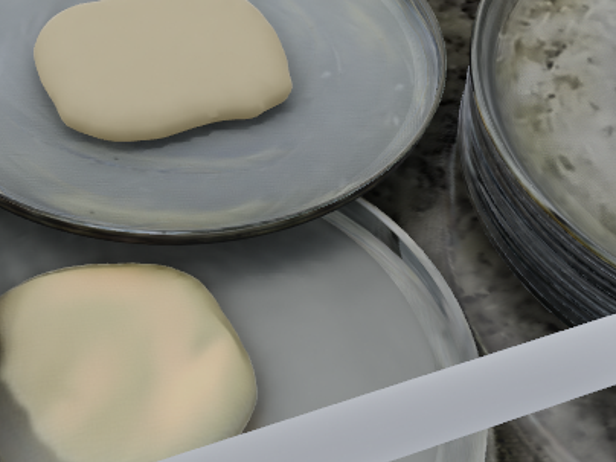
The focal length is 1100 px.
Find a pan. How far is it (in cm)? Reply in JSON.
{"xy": [543, 256], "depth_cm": 58.1}
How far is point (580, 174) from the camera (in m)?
0.583
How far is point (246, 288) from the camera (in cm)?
61.6
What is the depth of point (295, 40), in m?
0.720
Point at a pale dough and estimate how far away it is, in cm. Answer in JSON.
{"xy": [235, 69], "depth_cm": 66.5}
